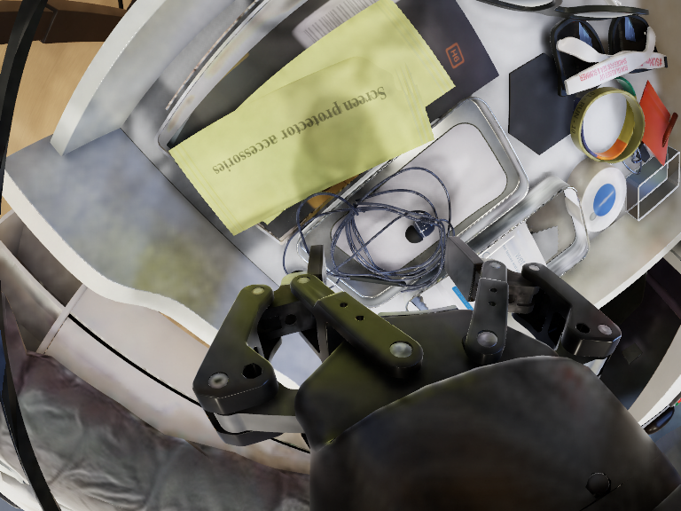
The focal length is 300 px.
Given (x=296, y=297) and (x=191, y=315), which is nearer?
(x=296, y=297)

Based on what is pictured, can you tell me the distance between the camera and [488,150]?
16.3 centimetres

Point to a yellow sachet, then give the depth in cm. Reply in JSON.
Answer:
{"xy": [395, 45], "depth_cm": 11.9}

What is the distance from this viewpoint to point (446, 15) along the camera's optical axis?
11.1 centimetres

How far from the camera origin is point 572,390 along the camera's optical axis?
0.033m

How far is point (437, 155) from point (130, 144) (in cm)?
19.2

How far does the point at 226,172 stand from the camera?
0.473ft

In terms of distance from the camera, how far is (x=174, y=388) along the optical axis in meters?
0.906

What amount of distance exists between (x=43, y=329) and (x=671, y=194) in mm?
1578

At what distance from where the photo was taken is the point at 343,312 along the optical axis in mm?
92

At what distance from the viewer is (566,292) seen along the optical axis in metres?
0.096

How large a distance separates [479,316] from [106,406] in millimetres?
971

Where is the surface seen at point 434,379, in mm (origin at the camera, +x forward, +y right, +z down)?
(70, 24, 32)

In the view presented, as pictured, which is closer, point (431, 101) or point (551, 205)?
point (431, 101)

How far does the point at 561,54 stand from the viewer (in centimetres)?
11.8

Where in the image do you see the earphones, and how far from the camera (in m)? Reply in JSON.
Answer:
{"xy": [421, 228], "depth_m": 0.185}

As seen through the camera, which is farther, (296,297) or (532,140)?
(532,140)

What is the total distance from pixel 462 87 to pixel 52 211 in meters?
0.211

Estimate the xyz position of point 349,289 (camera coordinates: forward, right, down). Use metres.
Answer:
(0.222, 0.007, 0.025)
